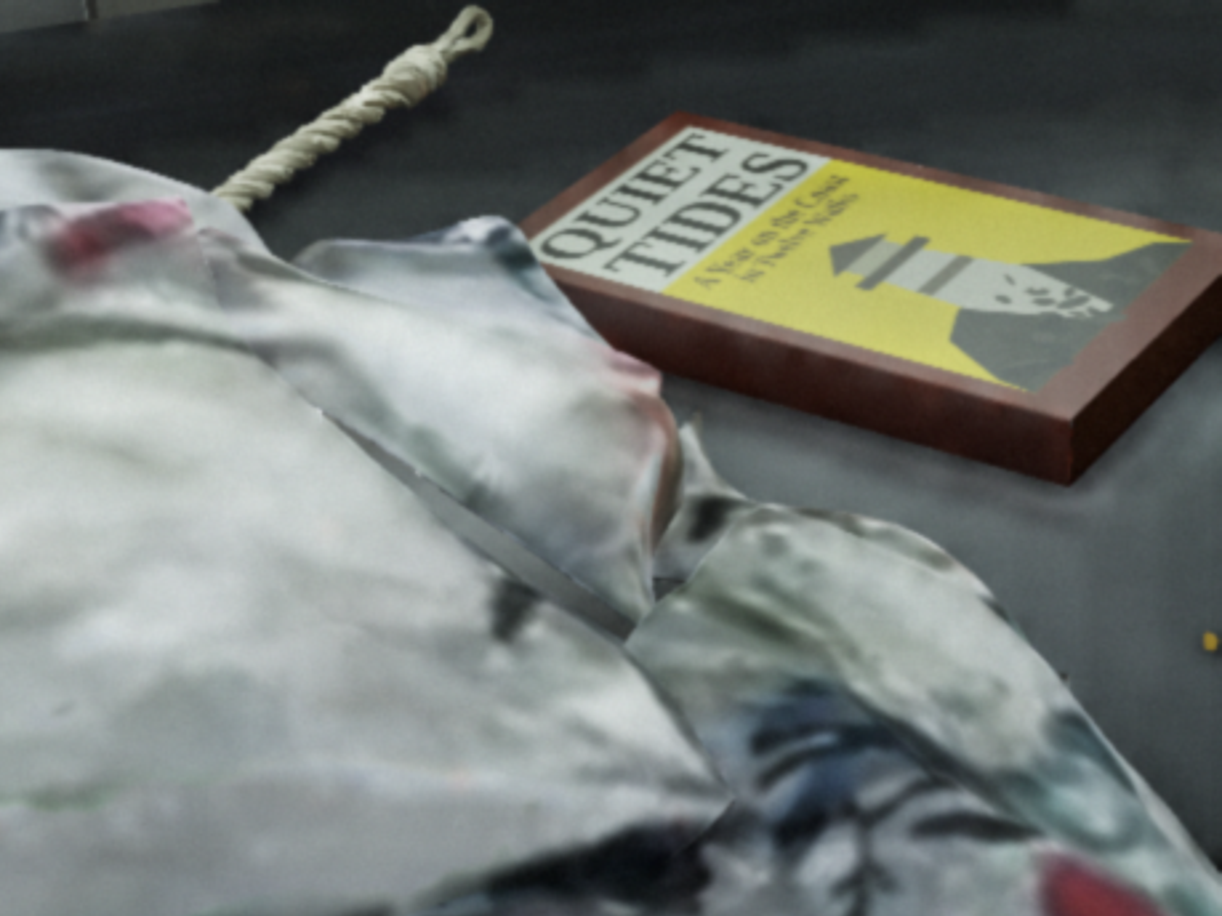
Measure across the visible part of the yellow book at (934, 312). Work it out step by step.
Actual span ≈ 18.8 cm
Edges: (525, 220), (1187, 369)
Span in the image = √((1187 - 525)² + (369 - 220)²) = 679 px
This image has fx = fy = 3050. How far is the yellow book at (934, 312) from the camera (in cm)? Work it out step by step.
Distance = focal length · actual span / span in the image = 3050 · 18.8 / 679 = 84.4 cm
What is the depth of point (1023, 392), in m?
0.761
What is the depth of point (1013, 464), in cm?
76.6
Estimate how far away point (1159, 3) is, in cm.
99.3
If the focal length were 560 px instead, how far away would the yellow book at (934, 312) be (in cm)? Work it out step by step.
Distance = focal length · actual span / span in the image = 560 · 18.8 / 679 = 15.5 cm
